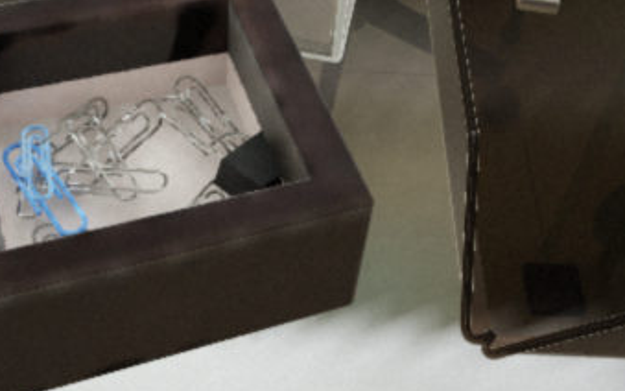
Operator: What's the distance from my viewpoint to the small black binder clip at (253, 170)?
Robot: 19.4 cm
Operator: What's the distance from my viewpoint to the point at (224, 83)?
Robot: 23.4 cm
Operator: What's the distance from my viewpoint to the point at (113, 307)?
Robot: 17.1 cm
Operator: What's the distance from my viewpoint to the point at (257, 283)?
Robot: 18.3 cm
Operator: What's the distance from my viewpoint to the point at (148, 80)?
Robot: 22.3 cm
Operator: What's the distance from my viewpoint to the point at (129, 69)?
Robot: 21.9 cm
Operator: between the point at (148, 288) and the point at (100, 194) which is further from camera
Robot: the point at (100, 194)
